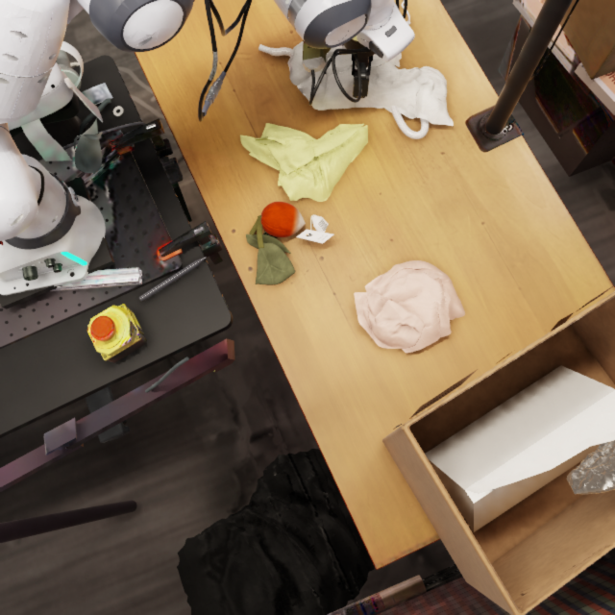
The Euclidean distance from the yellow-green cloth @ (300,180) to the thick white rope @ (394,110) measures 0.23 m.
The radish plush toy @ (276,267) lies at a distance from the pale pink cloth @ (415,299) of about 0.26 m.
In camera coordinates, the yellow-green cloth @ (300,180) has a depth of 1.27 m.
